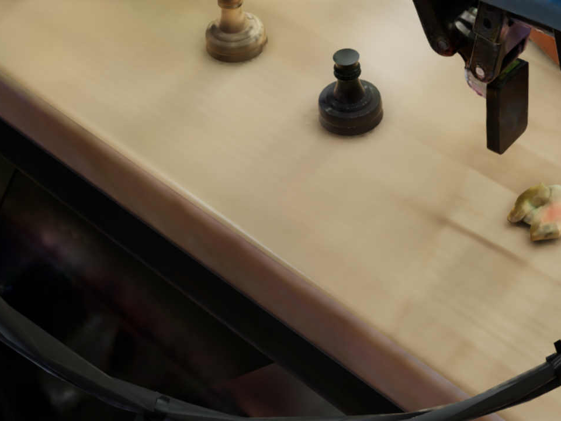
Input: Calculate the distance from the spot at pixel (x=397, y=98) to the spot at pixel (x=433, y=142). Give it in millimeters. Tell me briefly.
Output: Estimated: 37 mm.
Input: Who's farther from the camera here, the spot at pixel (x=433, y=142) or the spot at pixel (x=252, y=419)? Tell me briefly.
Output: The spot at pixel (x=433, y=142), by depth.
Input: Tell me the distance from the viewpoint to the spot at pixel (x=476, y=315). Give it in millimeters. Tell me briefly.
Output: Looks like 643 mm.
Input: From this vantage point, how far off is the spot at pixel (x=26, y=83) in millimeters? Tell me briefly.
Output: 781 mm.
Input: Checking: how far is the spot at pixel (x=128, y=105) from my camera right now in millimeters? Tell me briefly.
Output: About 761 mm.
